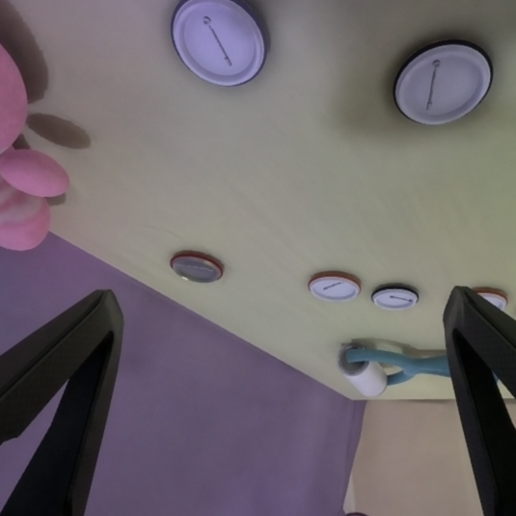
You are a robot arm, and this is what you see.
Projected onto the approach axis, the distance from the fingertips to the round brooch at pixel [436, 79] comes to 117 millimeters.
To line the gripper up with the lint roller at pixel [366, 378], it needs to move 99 millimeters to the right.
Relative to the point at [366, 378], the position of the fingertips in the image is higher.
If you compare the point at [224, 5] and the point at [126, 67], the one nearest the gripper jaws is the point at [224, 5].
